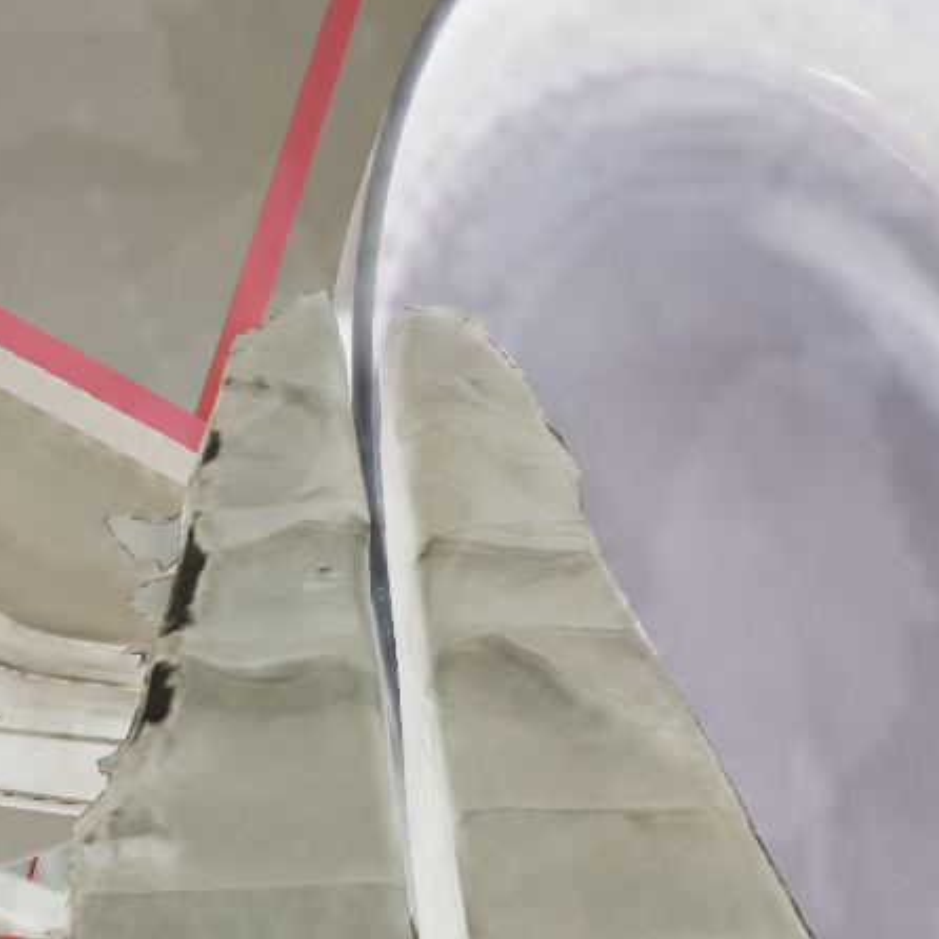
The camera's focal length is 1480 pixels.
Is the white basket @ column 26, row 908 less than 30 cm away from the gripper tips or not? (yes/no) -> no
